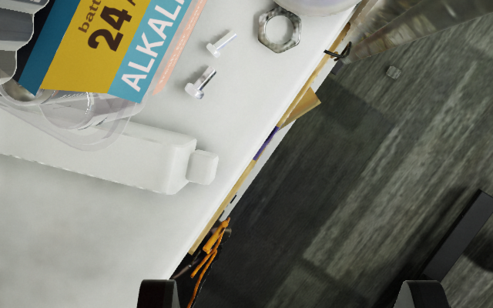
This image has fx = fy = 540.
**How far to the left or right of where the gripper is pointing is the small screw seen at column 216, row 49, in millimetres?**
20 left

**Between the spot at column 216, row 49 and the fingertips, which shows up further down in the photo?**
the fingertips

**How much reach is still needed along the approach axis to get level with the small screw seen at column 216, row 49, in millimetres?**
87

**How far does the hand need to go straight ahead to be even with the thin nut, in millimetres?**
87

